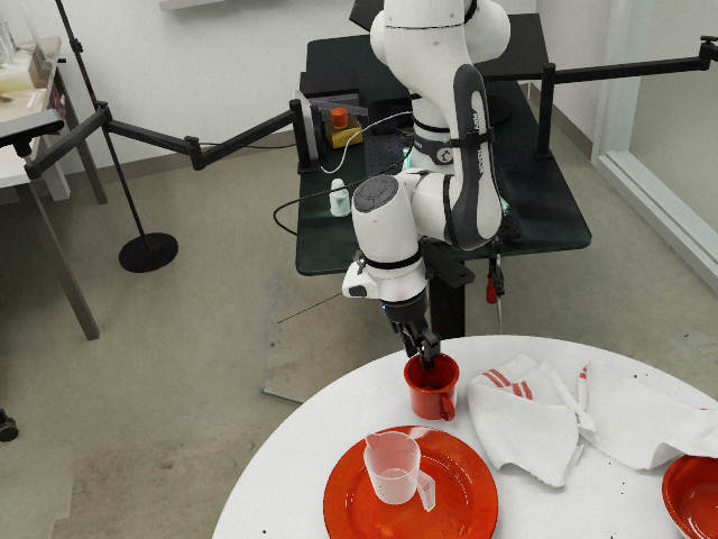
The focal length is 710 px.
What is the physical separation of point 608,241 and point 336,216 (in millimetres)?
1466

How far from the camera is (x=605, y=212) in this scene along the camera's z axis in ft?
9.179

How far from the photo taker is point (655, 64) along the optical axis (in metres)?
1.532

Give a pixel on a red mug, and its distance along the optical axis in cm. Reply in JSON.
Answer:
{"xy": [431, 403], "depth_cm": 116.6}

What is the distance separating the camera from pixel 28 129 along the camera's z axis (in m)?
1.365

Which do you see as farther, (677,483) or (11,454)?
(11,454)

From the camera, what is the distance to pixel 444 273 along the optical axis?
110.3 centimetres

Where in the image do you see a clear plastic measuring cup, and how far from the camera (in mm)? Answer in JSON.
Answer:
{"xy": [402, 463], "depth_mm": 1102}

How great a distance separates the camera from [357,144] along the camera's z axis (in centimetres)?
179.7

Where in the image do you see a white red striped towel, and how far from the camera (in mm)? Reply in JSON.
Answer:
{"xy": [647, 422], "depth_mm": 1132}

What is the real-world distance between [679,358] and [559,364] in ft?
3.713

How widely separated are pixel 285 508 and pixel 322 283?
156.3cm

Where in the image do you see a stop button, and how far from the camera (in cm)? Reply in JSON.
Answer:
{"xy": [339, 138], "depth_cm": 177.0}

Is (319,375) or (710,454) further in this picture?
(319,375)

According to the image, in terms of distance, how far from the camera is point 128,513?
6.425 feet

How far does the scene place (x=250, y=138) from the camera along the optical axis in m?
1.570

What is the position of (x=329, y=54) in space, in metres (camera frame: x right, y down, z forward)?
(-0.094, -0.680, 2.255)

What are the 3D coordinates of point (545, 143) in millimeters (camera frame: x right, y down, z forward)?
(431, -292, 1645)

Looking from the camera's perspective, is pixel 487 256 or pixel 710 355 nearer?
pixel 487 256

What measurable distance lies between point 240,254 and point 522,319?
1.120 m

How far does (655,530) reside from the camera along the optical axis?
101.5 cm
